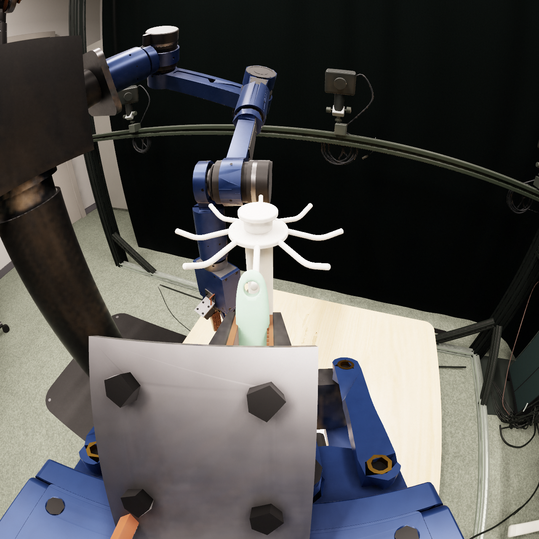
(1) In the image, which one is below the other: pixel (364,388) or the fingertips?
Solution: pixel (364,388)
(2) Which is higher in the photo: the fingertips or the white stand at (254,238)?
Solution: the white stand at (254,238)
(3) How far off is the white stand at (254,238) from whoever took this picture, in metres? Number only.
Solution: 0.17
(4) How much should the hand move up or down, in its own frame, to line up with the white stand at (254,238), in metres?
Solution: 0.05 up
